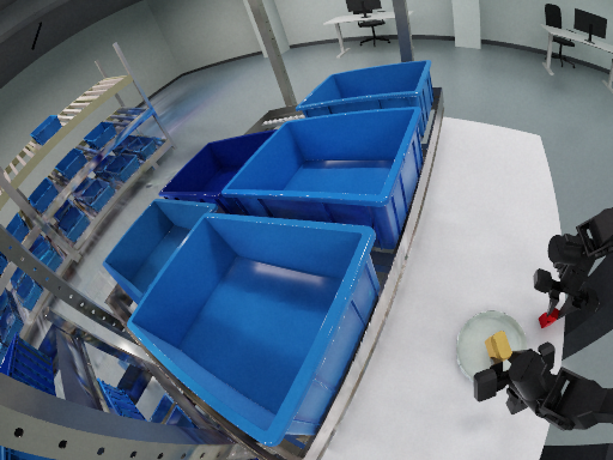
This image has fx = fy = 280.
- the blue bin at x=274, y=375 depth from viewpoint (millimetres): 500
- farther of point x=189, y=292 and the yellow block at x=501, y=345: point x=189, y=292
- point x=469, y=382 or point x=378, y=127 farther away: point x=378, y=127
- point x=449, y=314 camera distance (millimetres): 603
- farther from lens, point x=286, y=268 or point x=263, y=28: point x=263, y=28
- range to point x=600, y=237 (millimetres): 310
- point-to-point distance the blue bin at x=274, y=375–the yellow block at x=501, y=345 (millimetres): 467
